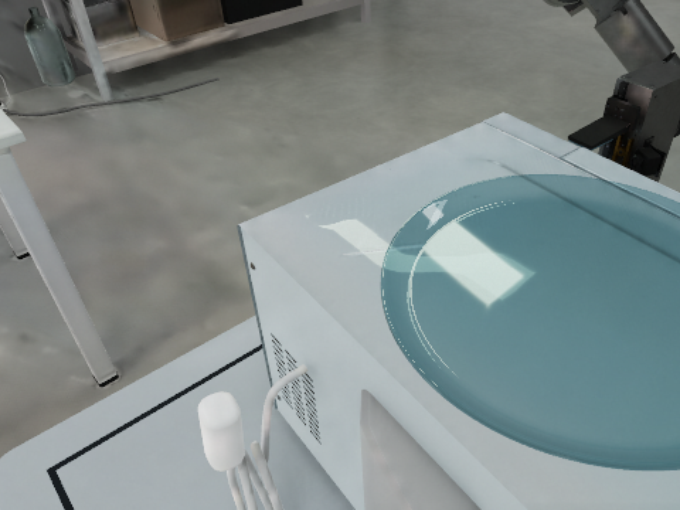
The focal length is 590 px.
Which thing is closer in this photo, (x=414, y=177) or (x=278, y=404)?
(x=414, y=177)

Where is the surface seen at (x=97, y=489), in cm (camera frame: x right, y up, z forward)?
(-23.0, -22.2, 57.2)

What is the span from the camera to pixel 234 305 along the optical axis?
188.3 centimetres

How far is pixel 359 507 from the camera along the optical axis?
507 mm

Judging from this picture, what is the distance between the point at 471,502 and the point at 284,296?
197 millimetres

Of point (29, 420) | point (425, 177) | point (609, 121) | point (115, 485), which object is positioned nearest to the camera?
point (425, 177)

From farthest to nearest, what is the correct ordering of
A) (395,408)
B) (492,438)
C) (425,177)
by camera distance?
(425,177) > (395,408) > (492,438)

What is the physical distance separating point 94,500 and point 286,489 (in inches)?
7.06

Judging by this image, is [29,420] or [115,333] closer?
[29,420]

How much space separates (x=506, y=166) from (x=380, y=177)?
11.0cm

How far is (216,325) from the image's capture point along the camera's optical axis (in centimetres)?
182.0

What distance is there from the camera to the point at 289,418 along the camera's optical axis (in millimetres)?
580

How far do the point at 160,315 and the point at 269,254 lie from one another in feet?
5.07

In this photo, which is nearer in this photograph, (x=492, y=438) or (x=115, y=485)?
(x=492, y=438)

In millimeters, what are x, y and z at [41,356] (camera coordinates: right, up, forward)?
(-865, -295, 1766)

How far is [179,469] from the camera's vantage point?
22.91 inches

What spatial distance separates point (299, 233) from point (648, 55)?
1.904 feet

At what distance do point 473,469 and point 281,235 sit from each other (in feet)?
0.71

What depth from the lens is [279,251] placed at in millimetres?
423

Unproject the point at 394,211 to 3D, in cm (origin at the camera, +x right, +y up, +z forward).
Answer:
(4.2, 3.3, 45.1)

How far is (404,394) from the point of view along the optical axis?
1.090ft

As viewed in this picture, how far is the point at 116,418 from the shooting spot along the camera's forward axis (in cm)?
63.3

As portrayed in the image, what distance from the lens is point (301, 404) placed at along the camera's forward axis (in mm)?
524
